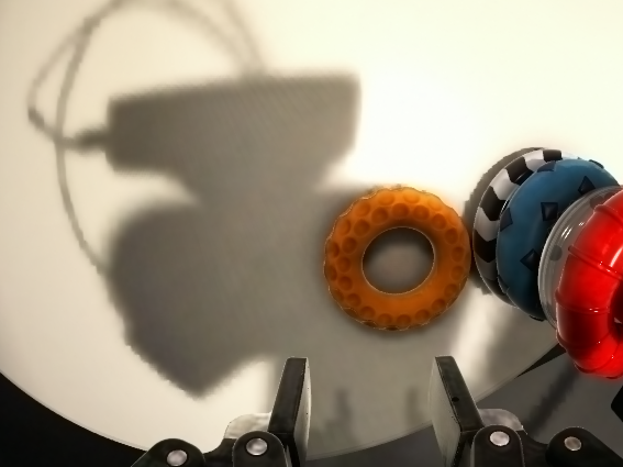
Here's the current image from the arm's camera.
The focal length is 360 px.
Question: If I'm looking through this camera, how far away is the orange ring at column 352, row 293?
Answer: About 19.8cm.

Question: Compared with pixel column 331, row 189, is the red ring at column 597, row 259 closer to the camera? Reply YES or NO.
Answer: YES.

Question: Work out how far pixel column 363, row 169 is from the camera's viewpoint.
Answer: About 20.3cm.

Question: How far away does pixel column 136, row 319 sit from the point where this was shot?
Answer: About 24.0cm.

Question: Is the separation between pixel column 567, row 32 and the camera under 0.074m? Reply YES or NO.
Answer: NO.

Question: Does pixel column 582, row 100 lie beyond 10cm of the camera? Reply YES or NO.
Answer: YES.

